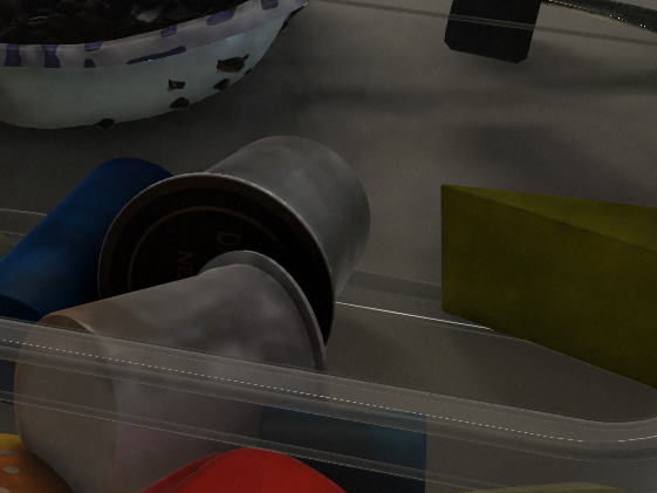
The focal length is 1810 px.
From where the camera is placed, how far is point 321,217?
1.224ft

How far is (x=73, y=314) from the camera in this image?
0.323 m

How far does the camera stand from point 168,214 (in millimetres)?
366

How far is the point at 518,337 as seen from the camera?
15.52 inches

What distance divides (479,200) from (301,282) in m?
0.046

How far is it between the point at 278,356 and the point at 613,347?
0.081 m

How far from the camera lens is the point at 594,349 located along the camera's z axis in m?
0.383

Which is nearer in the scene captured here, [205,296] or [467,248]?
[205,296]

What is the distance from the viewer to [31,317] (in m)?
0.366

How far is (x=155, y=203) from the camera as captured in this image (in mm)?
366

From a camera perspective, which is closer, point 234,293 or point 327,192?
point 234,293

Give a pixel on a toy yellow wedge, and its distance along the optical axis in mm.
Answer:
(603, 274), 373 mm

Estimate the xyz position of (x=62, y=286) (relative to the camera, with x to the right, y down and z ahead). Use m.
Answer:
(-0.055, 0.008, 0.373)

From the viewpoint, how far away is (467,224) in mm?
389

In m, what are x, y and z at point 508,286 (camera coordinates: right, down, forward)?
(0.039, 0.009, 0.389)

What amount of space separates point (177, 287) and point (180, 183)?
3.1cm

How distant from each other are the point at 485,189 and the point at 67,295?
0.091 m

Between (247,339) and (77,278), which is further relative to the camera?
(77,278)
